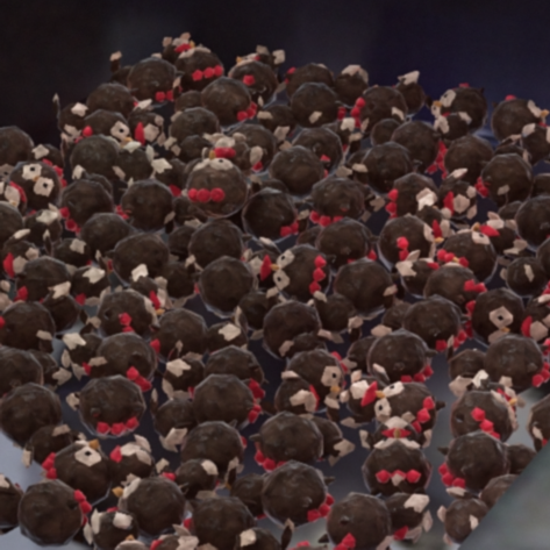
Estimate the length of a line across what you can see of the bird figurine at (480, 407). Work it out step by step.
Physical size ≈ 2.2 cm
Edges: (456, 400), (516, 418)
Size in pixels = sqrt((516 - 456)^2 + (418 - 400)^2) = 63 px
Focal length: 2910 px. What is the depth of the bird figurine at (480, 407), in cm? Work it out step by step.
Distance = focal length * physical size / size in pixels = 2910 * 2.2 / 63 = 101.6 cm
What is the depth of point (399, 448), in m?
0.983
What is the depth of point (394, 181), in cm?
117.0
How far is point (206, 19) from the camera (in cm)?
130.6
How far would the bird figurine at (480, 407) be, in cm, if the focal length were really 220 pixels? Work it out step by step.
Distance = focal length * physical size / size in pixels = 220 * 2.2 / 63 = 7.7 cm
